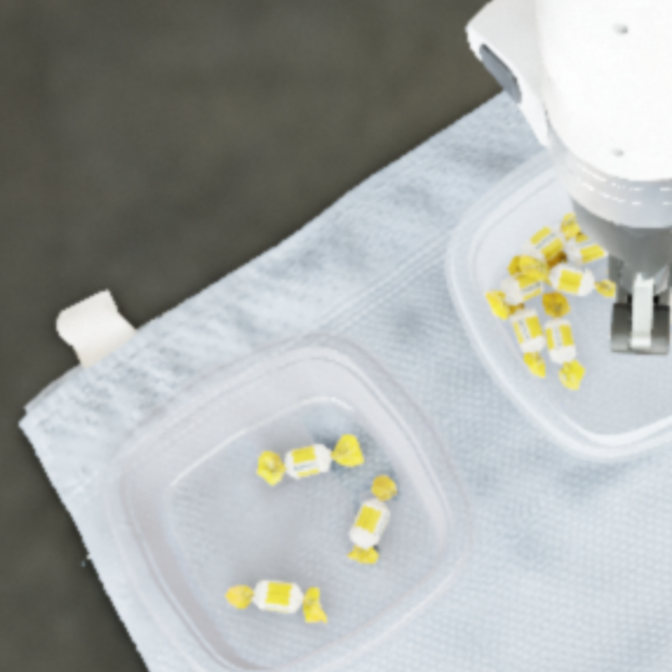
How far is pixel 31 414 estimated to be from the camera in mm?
930

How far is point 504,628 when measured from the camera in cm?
84.5

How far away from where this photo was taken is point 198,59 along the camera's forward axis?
1.008 meters

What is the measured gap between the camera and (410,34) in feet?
3.248

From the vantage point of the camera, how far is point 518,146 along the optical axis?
0.942 m

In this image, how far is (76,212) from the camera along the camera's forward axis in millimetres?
984

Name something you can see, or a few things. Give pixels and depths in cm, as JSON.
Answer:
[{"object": "clear plastic container", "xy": [184, 565], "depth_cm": 88.2}, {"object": "sweet", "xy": [351, 457], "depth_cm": 88.1}]

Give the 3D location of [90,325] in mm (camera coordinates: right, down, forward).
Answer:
(-144, -6, 949)

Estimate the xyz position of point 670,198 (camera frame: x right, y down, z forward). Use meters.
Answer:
(0.133, -0.055, 0.633)

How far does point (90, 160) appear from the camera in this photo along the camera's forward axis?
995 millimetres

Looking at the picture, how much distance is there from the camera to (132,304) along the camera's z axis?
3.138 feet
